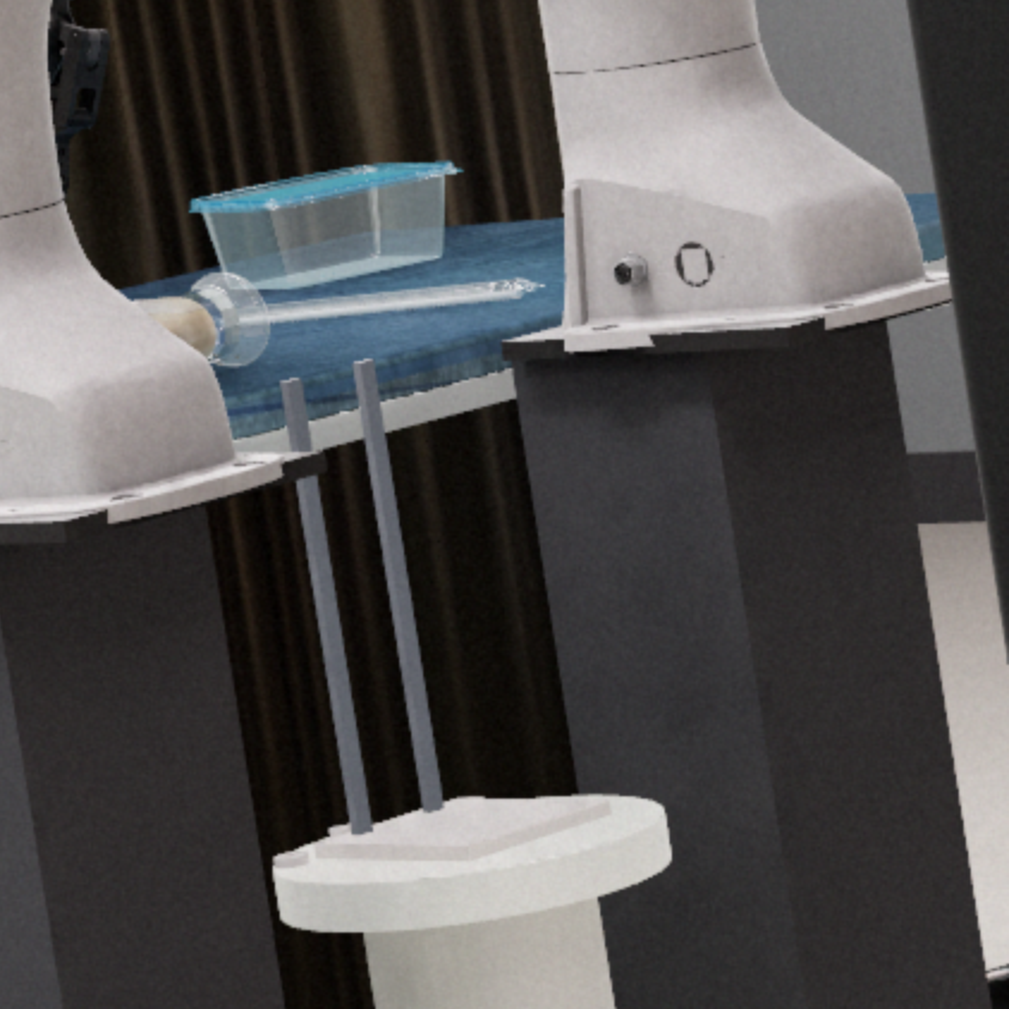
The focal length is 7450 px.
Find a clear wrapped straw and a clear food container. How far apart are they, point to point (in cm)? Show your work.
Clear wrapped straw: at (467, 292), depth ~ 420.9 cm
Clear food container: at (307, 237), depth ~ 447.4 cm
Offset across the image ~ 8.7 cm
Depth offset = 447.4 - 420.9 = 26.5 cm
Straight-line distance = sqrt(offset across the image**2 + depth offset**2) = sqrt(8.7**2 + 26.5**2) = 27.9 cm
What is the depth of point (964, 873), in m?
3.929
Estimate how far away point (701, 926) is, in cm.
388.7
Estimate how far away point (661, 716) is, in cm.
388.4
